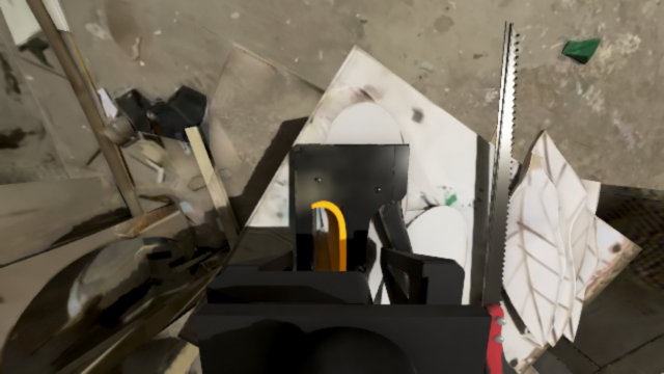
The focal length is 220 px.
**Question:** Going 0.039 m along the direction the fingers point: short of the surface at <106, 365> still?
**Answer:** yes

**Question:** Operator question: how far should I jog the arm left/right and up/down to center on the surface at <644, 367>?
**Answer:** 0.317 m to the right, 0.134 m down

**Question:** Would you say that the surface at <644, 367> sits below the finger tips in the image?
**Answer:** yes

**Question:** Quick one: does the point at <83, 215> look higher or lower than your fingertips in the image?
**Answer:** higher

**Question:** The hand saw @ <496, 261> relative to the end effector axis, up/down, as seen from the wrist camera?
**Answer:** 0.008 m down

